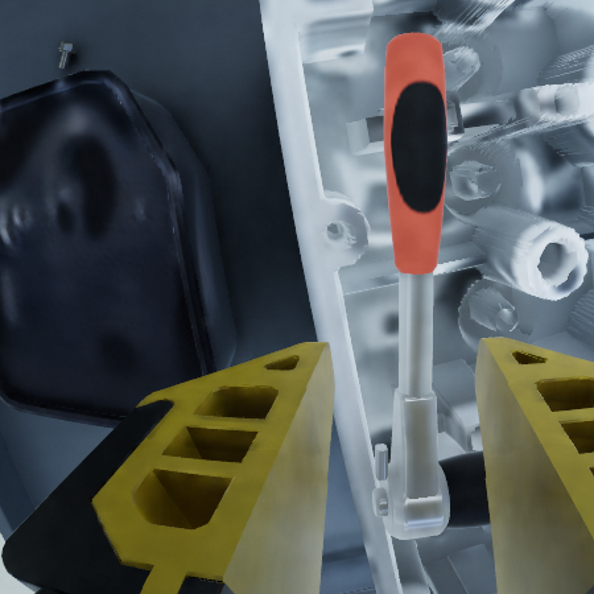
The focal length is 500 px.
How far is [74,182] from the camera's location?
0.705 ft

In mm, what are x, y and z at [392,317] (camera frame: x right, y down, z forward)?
(32, 7, 167)

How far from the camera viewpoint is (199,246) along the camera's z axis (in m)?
0.250

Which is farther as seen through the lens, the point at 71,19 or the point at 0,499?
the point at 0,499

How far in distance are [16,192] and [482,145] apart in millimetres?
210

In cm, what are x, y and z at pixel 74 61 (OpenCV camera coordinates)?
(-15.1, -14.6, 28.0)

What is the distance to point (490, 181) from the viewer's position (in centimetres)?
15.8

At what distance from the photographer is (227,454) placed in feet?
0.237

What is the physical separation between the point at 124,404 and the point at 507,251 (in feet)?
0.622

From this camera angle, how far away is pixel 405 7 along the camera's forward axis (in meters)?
0.141

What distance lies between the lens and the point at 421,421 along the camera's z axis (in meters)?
0.114

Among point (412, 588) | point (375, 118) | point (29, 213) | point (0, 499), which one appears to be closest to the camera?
point (375, 118)

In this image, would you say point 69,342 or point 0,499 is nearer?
point 69,342

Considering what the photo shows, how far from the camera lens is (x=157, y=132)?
22.8 cm

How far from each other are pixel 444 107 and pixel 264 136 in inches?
8.04

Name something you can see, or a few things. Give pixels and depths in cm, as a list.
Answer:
- black engine cover [95,242]: 22.0 cm
- ratchet wrench [415,126]: 10.1 cm

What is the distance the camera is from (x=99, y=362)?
0.761 ft

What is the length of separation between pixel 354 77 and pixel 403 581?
0.175m
